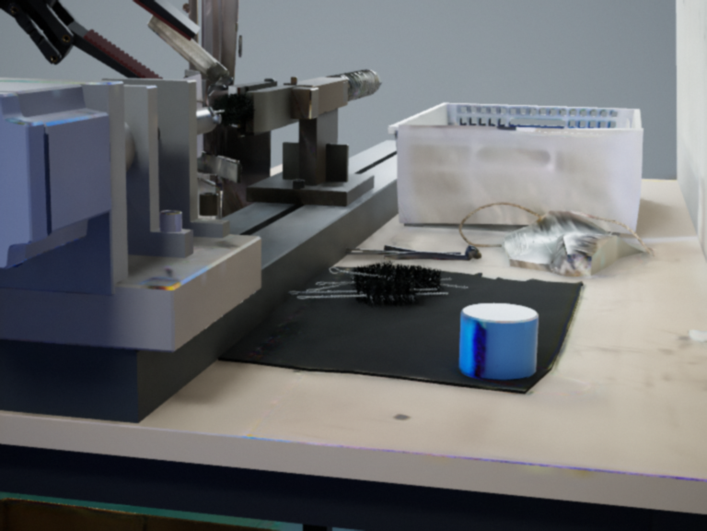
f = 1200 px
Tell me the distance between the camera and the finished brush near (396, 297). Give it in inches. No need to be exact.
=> 37
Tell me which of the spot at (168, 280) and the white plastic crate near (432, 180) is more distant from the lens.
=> white plastic crate near (432, 180)
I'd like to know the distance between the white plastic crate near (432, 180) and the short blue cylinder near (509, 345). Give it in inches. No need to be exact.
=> 22
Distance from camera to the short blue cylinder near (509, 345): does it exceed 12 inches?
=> yes
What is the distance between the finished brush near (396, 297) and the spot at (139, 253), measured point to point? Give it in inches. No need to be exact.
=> 11
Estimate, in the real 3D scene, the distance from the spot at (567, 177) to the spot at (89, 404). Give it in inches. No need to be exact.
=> 28
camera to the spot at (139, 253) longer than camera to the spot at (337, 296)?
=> no
